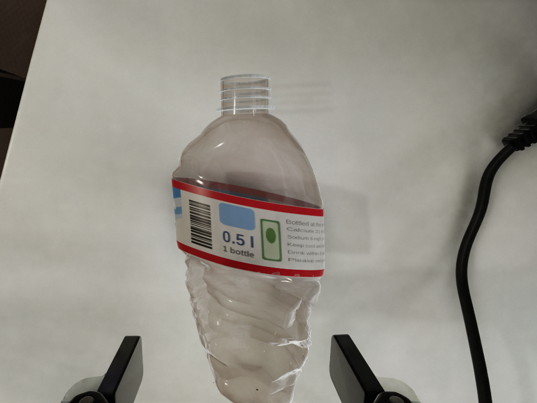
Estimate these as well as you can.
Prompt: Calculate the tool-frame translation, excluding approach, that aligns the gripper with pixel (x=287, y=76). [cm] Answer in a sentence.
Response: It's 3.2 cm right and 13.0 cm up.

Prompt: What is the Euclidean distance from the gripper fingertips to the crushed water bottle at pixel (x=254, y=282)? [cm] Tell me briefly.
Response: Close to 2.7 cm.

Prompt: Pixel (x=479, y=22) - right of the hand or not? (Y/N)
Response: Y.

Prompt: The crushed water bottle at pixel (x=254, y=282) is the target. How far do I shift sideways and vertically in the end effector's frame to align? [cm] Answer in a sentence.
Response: You'd move 1.0 cm right and 2.2 cm up.

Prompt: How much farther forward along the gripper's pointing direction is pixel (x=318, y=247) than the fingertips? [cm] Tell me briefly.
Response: 1.8 cm.

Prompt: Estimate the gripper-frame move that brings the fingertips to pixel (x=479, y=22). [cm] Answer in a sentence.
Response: You'd move 13.9 cm right, 15.9 cm up and 5.7 cm forward.

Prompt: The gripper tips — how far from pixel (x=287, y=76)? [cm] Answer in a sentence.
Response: It measures 14.7 cm.

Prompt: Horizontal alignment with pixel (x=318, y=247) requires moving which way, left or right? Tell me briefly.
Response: Right for pixel (x=318, y=247).

